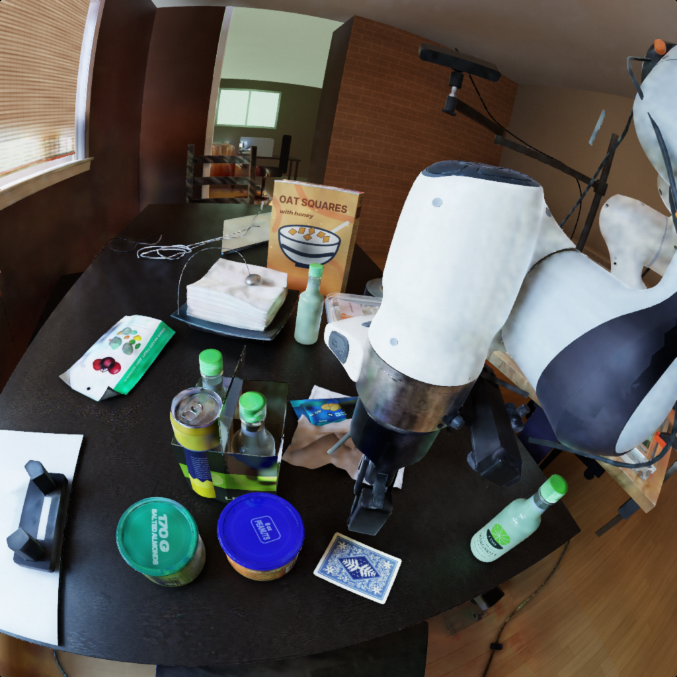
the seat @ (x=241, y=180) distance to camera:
170.8 centimetres
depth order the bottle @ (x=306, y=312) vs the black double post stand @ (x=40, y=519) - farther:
the bottle
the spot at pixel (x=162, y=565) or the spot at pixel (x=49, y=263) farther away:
the spot at pixel (x=49, y=263)
